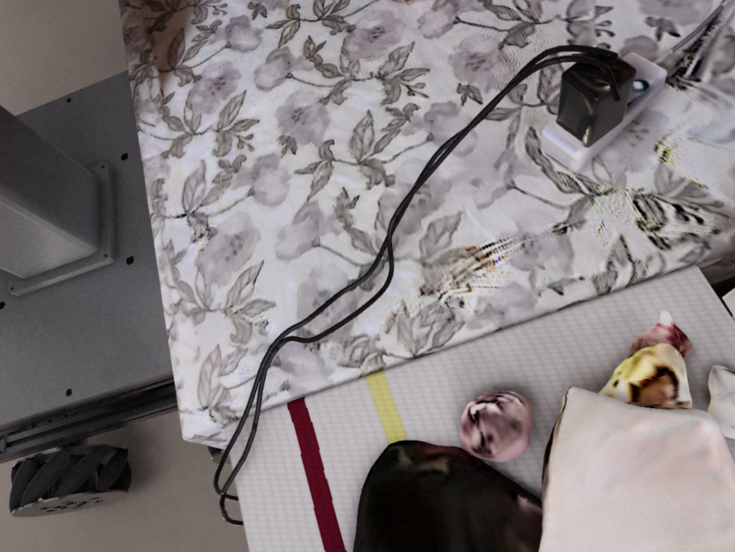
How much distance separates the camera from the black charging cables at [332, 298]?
487 millimetres.
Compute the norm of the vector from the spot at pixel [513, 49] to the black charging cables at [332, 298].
328 millimetres.
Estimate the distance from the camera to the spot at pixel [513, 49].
576 millimetres.
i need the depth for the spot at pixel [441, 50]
601 millimetres.
